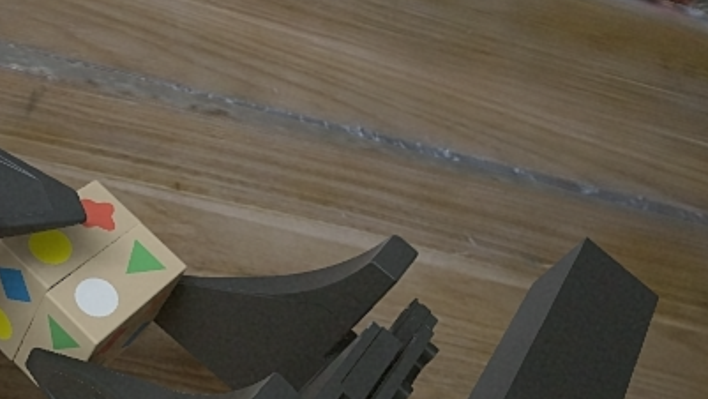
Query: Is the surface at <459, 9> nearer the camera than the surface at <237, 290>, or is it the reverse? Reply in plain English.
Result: Out of the surface at <459, 9> and the surface at <237, 290>, closest to the camera is the surface at <237, 290>.
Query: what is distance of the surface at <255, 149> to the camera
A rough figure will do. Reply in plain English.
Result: From the look of it, the surface at <255, 149> is 53 cm from the camera.
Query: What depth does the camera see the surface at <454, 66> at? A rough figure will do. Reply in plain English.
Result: The camera sees the surface at <454, 66> at a depth of 64 cm.
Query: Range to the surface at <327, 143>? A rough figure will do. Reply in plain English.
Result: The surface at <327, 143> lies at roughly 55 cm from the camera.
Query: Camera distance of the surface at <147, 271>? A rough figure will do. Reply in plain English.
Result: Seen from the camera, the surface at <147, 271> lies at a depth of 30 cm.
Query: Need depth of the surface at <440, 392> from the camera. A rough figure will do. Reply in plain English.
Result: In this image, the depth of the surface at <440, 392> is roughly 48 cm.
